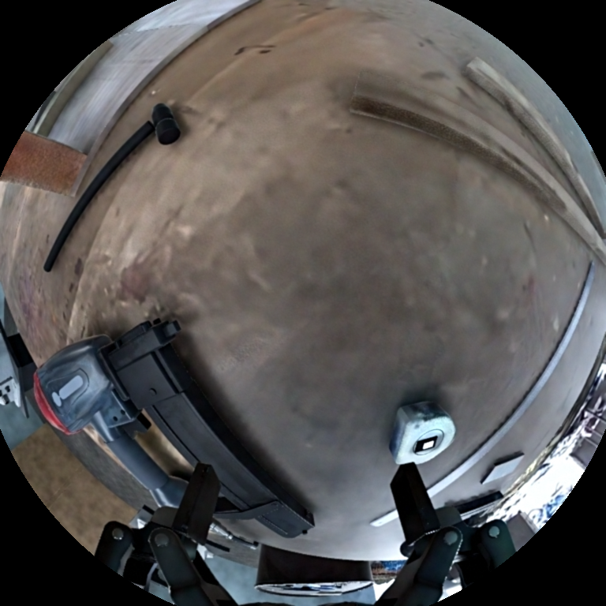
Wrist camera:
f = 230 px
the thin wooden strip seen at (433, 110) camera depth: 12.2 cm
distance between the spot at pixel (93, 349) and the white tape measure seen at (414, 435): 29.7 cm
camera-to-black hammer seen at (166, 124) distance: 12.7 cm
the spot at pixel (450, 477) depth from viewpoint: 20.8 cm
the metal ruler seen at (491, 444) distance from viewpoint: 20.1 cm
the white tape measure seen at (414, 435) depth estimate: 16.1 cm
camera range to the spot at pixel (200, 491): 6.2 cm
